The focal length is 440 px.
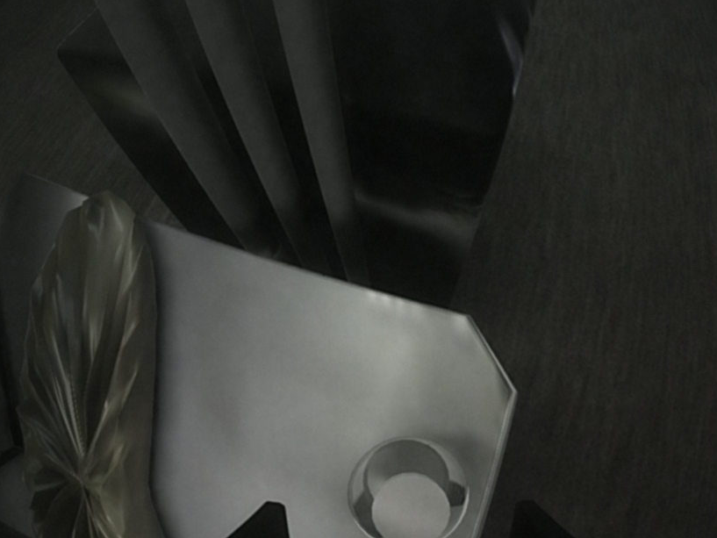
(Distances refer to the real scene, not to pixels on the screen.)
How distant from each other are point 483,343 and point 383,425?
3.99 inches

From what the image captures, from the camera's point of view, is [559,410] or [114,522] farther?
[559,410]

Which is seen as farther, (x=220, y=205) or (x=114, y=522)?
(x=220, y=205)

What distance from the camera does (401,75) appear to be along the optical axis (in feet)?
1.003

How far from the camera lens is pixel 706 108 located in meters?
1.081

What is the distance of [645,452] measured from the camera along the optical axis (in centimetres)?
74.2

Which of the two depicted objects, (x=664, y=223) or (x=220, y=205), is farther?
(x=664, y=223)

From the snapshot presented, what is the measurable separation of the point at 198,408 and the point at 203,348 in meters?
0.050

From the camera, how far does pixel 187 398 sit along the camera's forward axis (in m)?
0.332

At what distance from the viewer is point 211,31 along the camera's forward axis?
0.191 m

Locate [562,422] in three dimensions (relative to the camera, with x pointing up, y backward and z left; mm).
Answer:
(-328, -797, -410)

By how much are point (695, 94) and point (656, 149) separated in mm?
402

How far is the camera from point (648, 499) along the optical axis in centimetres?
70.0

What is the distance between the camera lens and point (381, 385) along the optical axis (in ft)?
1.065

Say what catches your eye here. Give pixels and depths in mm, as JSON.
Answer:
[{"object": "plastic bag", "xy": [86, 369], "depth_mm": 302}]

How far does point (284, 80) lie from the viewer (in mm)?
314

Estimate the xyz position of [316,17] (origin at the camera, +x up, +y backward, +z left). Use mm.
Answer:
(111, -172, 21)

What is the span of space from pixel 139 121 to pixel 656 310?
1.082 meters
